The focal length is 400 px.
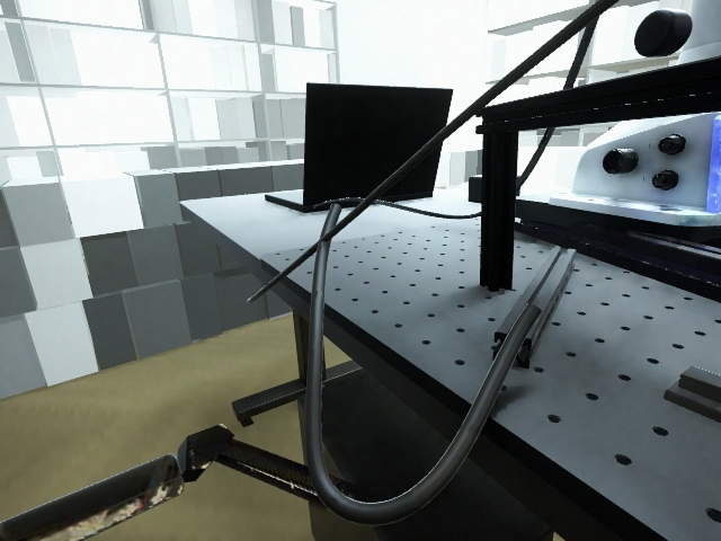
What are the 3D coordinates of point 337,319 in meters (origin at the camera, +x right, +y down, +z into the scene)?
(-0.018, 0.038, 0.314)

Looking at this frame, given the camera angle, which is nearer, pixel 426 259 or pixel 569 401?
pixel 569 401

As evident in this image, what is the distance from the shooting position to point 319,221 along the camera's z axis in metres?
0.736

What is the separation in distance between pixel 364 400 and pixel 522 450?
2.153ft

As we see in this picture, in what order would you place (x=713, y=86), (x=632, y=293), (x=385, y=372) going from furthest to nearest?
1. (x=632, y=293)
2. (x=385, y=372)
3. (x=713, y=86)

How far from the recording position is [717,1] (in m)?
0.320

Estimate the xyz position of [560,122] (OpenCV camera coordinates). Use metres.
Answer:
(0.119, -0.088, 0.240)

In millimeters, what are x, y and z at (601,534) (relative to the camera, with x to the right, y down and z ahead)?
(94, 103, 158)

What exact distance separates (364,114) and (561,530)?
0.740 m

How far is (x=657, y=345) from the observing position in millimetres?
246

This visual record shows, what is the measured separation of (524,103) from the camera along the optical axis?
10.57 inches

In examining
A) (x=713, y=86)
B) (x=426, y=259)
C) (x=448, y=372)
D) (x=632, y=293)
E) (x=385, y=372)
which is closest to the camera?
(x=713, y=86)

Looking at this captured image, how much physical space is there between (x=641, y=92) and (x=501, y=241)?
15.4cm

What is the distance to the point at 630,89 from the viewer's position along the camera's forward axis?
0.638ft

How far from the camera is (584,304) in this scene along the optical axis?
0.308 meters

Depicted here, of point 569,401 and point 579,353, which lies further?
point 579,353

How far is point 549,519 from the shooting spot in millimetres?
179

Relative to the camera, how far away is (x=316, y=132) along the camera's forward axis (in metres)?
0.751

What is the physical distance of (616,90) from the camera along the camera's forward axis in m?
0.202

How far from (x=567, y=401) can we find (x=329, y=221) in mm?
170

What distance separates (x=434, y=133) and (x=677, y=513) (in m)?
0.849

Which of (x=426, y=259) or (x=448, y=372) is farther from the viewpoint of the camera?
(x=426, y=259)

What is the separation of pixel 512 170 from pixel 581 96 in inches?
3.69
